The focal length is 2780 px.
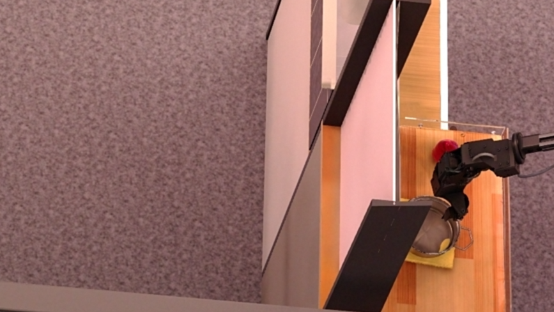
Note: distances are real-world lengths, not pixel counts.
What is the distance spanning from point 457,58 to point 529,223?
1.159 ft

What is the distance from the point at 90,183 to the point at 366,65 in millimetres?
892

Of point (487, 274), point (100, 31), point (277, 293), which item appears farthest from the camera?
point (100, 31)

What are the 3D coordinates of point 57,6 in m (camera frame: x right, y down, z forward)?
(-0.402, -0.275, 5.094)

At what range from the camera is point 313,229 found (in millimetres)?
4382

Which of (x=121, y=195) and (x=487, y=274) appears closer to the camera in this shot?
(x=487, y=274)

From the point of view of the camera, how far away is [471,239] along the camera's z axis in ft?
14.13

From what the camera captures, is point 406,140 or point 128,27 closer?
point 406,140

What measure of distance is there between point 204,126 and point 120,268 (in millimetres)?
328

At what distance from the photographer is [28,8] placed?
5.08 meters

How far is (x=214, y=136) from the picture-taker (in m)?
5.03

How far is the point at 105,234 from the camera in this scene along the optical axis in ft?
16.09

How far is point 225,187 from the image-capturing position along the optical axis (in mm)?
4986

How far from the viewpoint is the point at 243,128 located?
5.04 metres

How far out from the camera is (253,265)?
4.93 m

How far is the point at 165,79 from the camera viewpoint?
506.3 centimetres

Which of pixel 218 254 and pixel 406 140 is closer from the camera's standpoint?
pixel 406 140

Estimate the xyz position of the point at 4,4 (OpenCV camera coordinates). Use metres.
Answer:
(-0.499, -0.276, 5.077)

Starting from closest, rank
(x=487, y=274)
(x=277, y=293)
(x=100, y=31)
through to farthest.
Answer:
1. (x=487, y=274)
2. (x=277, y=293)
3. (x=100, y=31)

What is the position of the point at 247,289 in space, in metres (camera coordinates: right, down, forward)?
(-0.052, 0.236, 4.903)

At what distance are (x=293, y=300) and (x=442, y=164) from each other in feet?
1.55

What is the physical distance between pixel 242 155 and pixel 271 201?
0.535 feet

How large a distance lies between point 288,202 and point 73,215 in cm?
44.6
